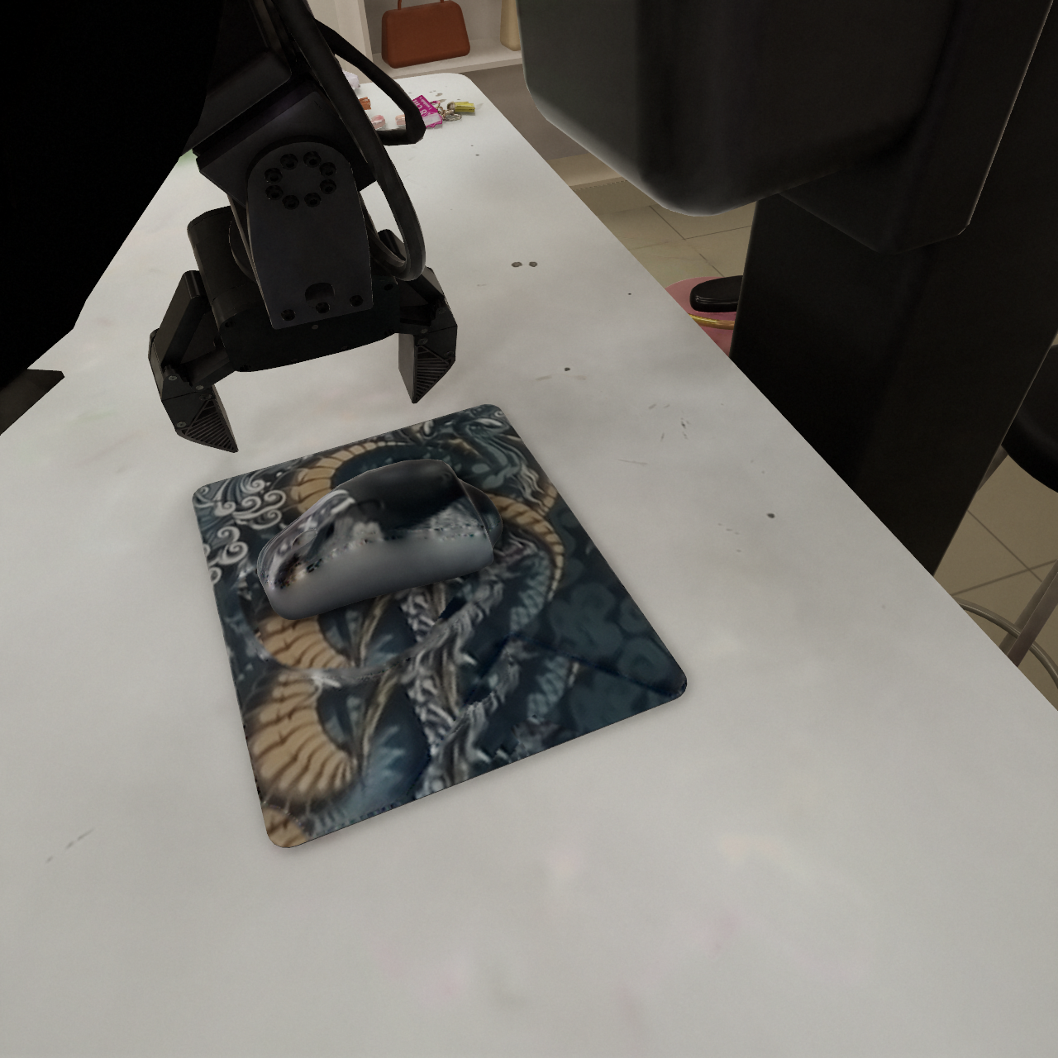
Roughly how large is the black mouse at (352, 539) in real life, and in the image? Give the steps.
True size ≈ 12.1 cm
Edges: (257, 565), (492, 502)
Size in the image = √((492 - 257)² + (565 - 502)²) = 243 px
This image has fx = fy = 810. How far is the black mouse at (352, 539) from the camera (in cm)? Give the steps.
Depth = focal length · true size / size in the image = 810 · 12.1 / 243 = 40.3 cm
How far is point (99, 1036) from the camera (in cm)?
27.3
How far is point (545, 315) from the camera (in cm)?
57.8
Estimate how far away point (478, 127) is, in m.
0.83
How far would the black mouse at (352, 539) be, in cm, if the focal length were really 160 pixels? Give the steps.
Depth = focal length · true size / size in the image = 160 · 12.1 / 243 = 8.0 cm
